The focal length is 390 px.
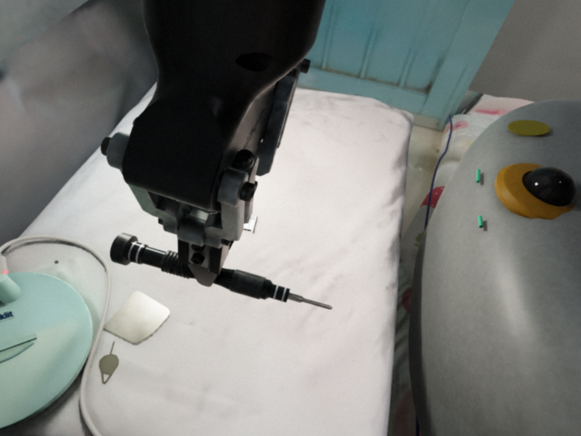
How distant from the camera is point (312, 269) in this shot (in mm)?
378

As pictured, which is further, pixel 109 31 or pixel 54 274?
pixel 109 31

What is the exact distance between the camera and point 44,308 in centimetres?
29.9

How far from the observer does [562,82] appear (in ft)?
3.710

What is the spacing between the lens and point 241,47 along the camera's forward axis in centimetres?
9.4

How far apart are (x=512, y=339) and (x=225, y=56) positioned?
26.4cm

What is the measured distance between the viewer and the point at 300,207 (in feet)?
1.419

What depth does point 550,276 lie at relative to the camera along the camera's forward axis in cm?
27.0

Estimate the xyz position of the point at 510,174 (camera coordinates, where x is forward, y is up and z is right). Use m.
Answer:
(0.336, 0.037, 0.191)

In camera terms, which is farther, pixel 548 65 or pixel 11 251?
pixel 548 65

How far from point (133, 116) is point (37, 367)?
339mm

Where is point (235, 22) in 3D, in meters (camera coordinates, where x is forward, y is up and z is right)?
(0.090, 0.044, -0.012)

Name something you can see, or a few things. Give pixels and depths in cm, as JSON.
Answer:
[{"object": "black screwdriver", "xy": [163, 260], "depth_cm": 20.9}, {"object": "grey metal pry card", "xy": [127, 319], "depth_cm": 32.0}]

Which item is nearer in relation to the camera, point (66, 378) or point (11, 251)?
point (66, 378)

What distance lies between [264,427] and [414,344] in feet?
0.653

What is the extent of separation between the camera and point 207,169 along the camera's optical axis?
0.322 ft

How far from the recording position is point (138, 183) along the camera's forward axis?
0.102 metres

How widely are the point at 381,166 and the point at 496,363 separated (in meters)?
0.288
